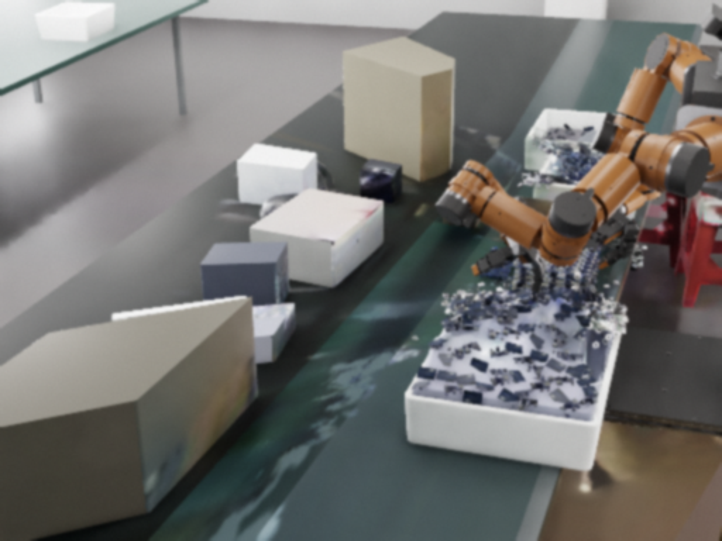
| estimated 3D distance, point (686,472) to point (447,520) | 0.62 meters. |
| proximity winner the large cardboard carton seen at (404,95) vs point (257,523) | Point (257,523). |
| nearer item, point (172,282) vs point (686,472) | Point (686,472). |
